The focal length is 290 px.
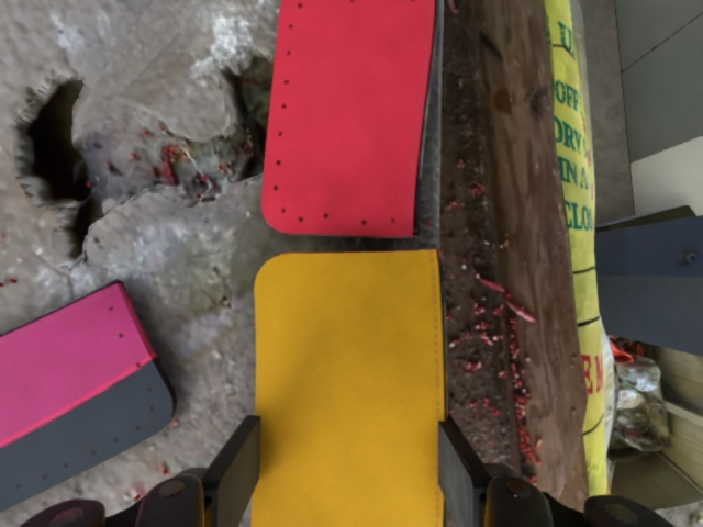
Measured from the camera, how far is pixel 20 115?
136mm

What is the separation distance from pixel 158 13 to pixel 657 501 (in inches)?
53.91

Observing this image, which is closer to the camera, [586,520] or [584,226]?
[586,520]

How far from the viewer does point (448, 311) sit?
160mm

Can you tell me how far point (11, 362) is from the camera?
4.88 inches

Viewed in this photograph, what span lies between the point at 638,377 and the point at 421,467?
3.593ft

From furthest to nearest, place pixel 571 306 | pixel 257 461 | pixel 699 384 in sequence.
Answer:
1. pixel 699 384
2. pixel 571 306
3. pixel 257 461

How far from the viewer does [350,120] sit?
0.419 ft

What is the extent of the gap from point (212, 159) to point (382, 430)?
0.448 feet

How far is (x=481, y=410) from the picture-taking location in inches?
6.25

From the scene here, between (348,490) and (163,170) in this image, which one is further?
(163,170)

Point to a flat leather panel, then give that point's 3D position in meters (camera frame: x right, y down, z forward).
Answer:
[84,363], at (-0.115, 0.043, 0.124)

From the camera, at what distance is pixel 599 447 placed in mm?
181

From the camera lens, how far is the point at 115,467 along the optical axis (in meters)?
0.131

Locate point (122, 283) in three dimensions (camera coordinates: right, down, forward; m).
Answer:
(-0.102, 0.009, 0.128)

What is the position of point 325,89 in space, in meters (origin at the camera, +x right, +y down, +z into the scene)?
(-0.012, -0.078, 0.129)

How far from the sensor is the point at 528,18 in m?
0.169

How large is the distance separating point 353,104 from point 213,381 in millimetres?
140
